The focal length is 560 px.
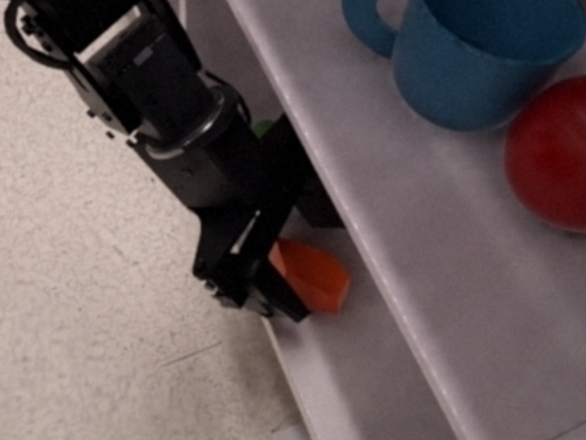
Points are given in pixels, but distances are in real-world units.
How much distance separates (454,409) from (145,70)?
0.518 ft

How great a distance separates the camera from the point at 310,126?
7.48 inches

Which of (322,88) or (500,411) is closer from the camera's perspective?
(500,411)

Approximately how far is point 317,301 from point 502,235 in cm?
13.9

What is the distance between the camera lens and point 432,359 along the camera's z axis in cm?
15.6

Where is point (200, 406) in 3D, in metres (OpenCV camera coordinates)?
(-0.063, 0.127, 0.391)

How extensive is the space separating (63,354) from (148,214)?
123mm

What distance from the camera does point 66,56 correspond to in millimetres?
195

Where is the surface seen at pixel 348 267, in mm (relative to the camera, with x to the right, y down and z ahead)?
(32, 27, 329)

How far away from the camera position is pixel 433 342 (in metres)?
0.159

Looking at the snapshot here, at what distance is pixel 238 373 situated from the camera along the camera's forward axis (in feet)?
1.330

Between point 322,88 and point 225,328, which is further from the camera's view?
point 225,328

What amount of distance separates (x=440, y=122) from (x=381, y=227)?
45mm

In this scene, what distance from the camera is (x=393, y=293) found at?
164 millimetres

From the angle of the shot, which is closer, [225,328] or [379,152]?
[379,152]

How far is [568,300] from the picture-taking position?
0.172 m

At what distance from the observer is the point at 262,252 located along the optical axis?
267 millimetres
